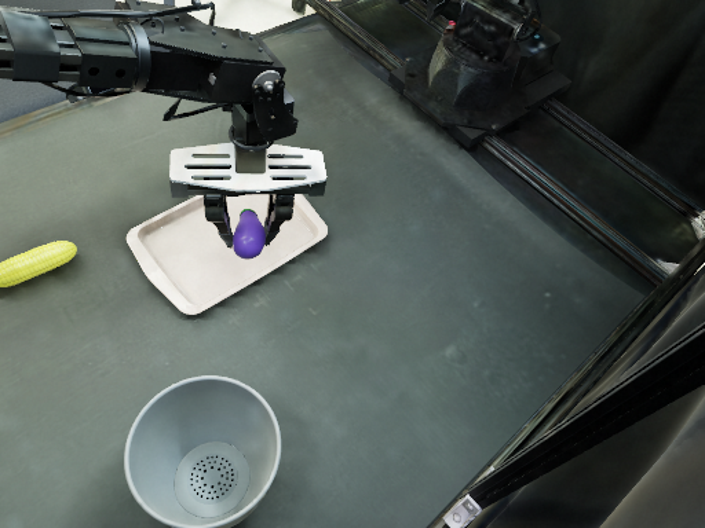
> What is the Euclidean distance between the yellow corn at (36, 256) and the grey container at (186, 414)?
265 mm.
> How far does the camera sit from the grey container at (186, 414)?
518 mm.
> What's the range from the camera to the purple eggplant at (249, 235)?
591 mm.
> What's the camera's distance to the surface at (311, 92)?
886 mm.
